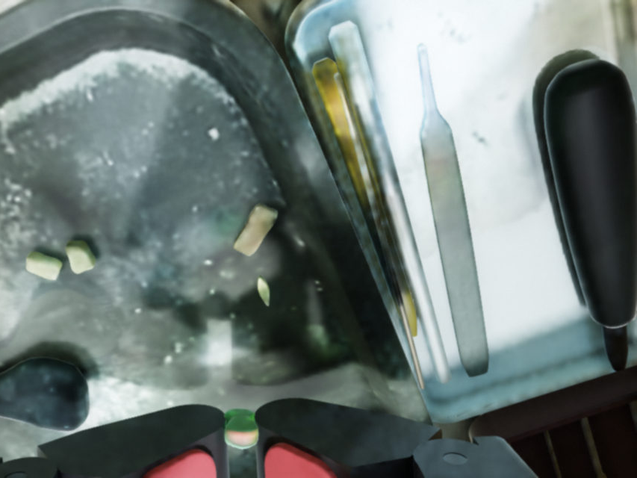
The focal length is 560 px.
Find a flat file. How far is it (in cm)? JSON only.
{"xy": [433, 137], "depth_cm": 19.9}
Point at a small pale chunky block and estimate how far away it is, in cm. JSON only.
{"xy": [81, 255], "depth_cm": 20.8}
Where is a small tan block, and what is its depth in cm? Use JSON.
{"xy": [264, 219], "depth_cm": 20.7}
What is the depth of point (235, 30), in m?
0.17
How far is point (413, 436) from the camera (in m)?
0.16
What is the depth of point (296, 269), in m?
0.22
